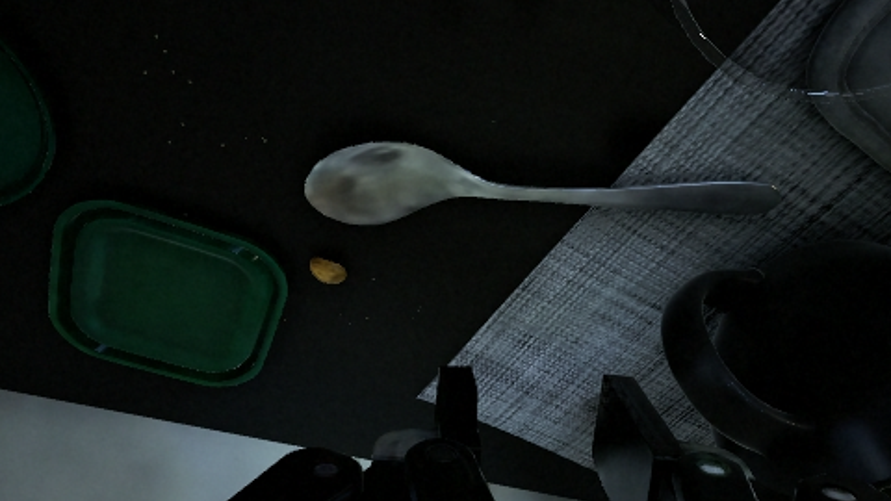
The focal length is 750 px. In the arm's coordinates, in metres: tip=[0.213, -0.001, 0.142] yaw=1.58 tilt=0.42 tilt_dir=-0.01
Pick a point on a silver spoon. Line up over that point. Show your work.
Silver spoon: pixel (355, 171)
Spot straight below the gripper: (504, 138)
Gap right in the image ≈ -0.051 m
Gap up in the image ≈ -0.015 m
Image right, in the arm's axes = (cos(yaw), sin(yaw)) = (cos(1.58), sin(1.58)) = (-0.009, 1.000)
Image up, in the arm's axes = (-sin(yaw), cos(yaw)) = (-1.000, -0.009)
Move = gap right · image right + gap up · image up = -0.051 · (-0.009, 1.000) + (-0.015) · (-1.000, -0.009) = (0.015, -0.051) m
Goal = tip + move = (0.213, -0.001) + (0.015, -0.051) = (0.228, -0.052) m
Distance to move = √(0.015² + (-0.051)²) = 0.053 m
Lined up before moving (within 0.02 m)? 0.053 ≥ 0.02, so no
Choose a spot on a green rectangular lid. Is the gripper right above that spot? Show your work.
Green rectangular lid: pixel (219, 333)
Spot straight below the gripper: (504, 138)
Gap right in the image ≈ -0.110 m
Gap up in the image ≈ -0.103 m
Image right, in the arm's axes = (cos(yaw), sin(yaw)) = (cos(1.58), sin(1.58)) = (-0.009, 1.000)
Image up, in the arm's axes = (-sin(yaw), cos(yaw)) = (-1.000, -0.009)
Move = gap right · image right + gap up · image up = -0.110 · (-0.009, 1.000) + (-0.103) · (-1.000, -0.009) = (0.104, -0.109) m
Goal = tip + move = (0.213, -0.001) + (0.104, -0.109) = (0.317, -0.110) m
Distance to move = √(0.104² + (-0.109)²) = 0.151 m
Lined up (within 0.02 m)? 0.151 ≥ 0.02, so no
